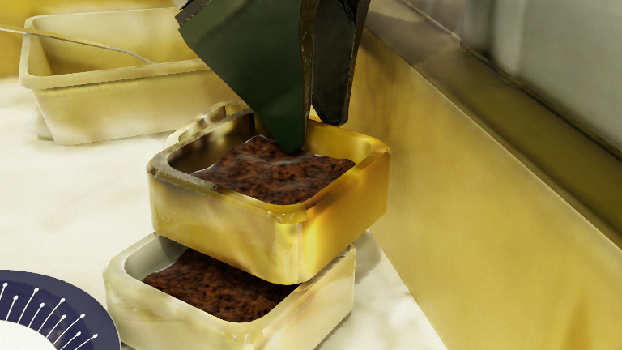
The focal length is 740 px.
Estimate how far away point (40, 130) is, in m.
0.552
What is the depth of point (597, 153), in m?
0.273
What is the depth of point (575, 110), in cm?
28.9
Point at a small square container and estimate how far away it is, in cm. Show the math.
Pixel: (264, 186)
Endpoints: (149, 160), (373, 224)
Span in the image = √((373 - 149)² + (224 - 160)²) = 233 px
Real span ≈ 11.0 cm
Distance = focal length · real span / span in the image = 740 · 11.0 / 233 = 34.9 cm
